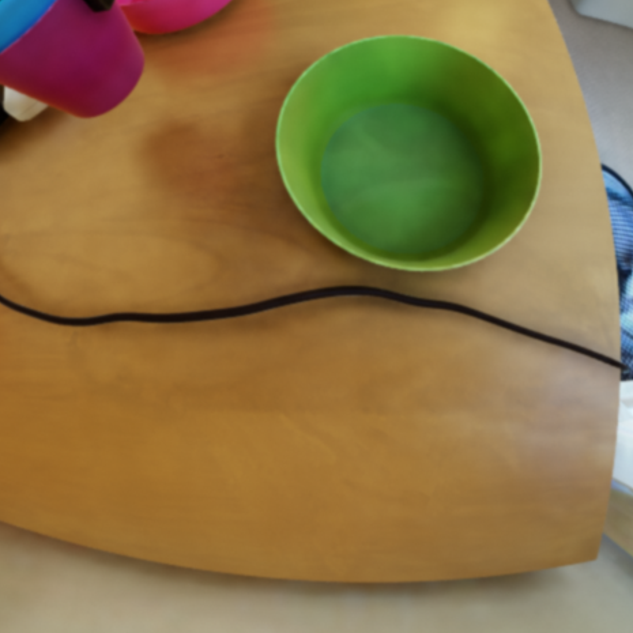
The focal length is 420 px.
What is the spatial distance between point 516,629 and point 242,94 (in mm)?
345

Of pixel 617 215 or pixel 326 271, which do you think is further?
pixel 617 215

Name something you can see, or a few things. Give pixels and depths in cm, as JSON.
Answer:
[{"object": "green bowl", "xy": [403, 132], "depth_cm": 21.4}, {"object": "black power cord", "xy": [4, 301], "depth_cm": 20.6}]

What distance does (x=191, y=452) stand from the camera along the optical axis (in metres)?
0.216

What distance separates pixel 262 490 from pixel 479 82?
0.241m

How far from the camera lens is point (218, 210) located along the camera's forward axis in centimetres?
22.3

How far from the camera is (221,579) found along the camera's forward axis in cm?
24.0

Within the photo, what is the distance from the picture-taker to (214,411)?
0.216 meters

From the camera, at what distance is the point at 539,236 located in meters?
0.207

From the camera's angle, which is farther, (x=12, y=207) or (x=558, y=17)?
(x=558, y=17)

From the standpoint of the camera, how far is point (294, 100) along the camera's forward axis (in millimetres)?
180

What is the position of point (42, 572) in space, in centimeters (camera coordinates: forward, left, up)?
(21.0, 18.8, -17.8)

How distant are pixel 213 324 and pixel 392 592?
0.200 m

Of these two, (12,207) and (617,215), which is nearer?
(12,207)

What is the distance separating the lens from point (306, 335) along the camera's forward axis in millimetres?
215

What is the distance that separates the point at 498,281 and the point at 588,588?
0.672 ft

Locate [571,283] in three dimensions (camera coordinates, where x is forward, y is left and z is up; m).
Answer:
(0.204, -0.141, 0.019)

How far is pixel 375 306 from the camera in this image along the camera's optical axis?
213 millimetres
